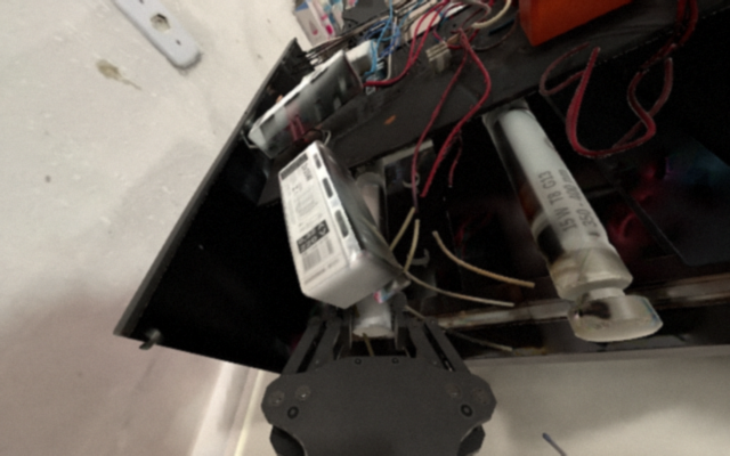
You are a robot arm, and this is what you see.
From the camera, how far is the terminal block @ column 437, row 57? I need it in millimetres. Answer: 206 mm
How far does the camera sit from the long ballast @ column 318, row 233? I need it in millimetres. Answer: 126 mm
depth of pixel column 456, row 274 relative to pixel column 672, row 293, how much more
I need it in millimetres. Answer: 183 mm
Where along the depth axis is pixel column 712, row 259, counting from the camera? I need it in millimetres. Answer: 143 mm
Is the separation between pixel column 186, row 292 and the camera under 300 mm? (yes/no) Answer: yes
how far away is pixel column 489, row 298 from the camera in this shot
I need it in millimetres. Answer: 190 mm
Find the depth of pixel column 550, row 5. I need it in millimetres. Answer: 150 mm
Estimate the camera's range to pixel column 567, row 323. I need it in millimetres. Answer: 159 mm
